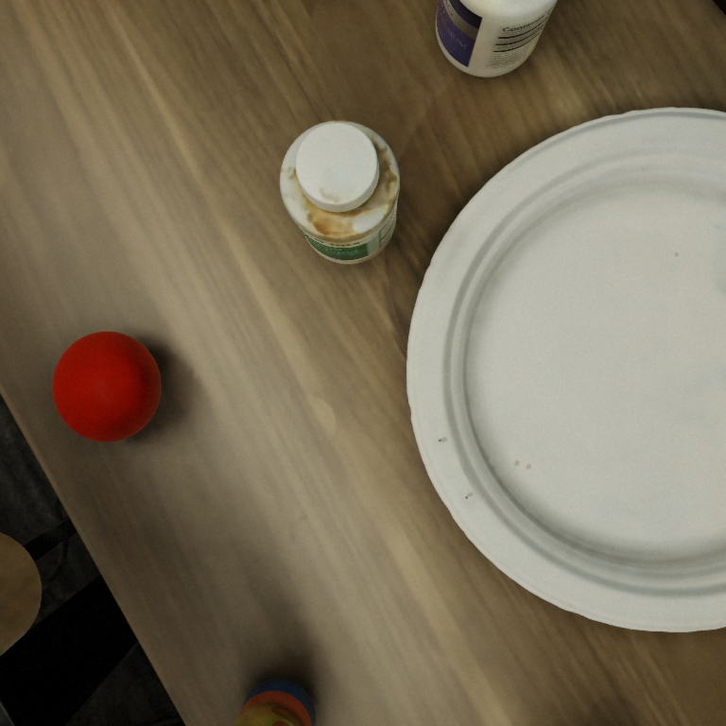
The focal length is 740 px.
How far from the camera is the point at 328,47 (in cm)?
33.1

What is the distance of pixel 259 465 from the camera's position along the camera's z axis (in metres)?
0.334

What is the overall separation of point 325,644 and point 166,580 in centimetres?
7.7

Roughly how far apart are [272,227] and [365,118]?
0.064m

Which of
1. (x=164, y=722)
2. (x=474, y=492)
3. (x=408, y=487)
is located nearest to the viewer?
(x=474, y=492)

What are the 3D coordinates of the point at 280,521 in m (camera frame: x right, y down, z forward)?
(-0.037, 0.071, 0.334)

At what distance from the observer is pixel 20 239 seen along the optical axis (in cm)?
33.6

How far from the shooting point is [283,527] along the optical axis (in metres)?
0.334

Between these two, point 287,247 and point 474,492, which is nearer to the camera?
point 474,492

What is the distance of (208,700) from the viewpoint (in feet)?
1.102

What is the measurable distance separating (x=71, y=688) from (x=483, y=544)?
547 millimetres

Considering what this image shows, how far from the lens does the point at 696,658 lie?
0.329m

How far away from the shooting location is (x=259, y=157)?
13.10 inches

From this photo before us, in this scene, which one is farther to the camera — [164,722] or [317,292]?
[164,722]

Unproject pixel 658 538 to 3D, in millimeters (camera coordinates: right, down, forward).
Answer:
(130, 77, 328)

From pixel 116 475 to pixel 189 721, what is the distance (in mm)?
116

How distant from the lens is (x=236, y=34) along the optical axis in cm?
33.3
